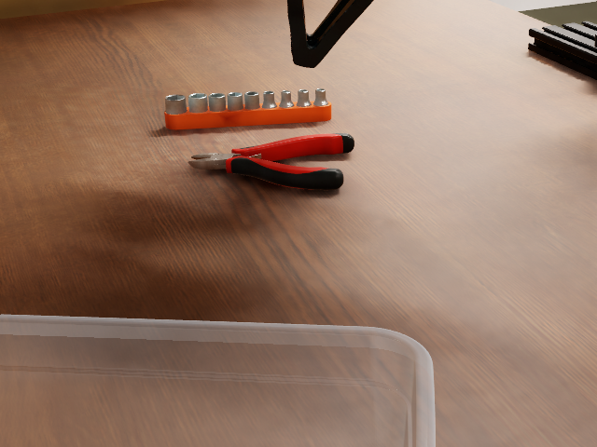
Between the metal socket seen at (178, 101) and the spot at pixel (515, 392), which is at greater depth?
The metal socket seen at (178, 101)
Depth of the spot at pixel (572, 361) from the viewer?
528 millimetres
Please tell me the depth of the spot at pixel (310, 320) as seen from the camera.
574 millimetres
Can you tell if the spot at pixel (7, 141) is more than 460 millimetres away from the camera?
Yes
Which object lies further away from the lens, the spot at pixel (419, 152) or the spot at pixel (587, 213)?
The spot at pixel (419, 152)
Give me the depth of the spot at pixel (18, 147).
833 millimetres
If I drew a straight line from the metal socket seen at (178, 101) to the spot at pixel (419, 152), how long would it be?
183 millimetres
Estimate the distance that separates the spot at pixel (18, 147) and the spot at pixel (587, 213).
401 millimetres
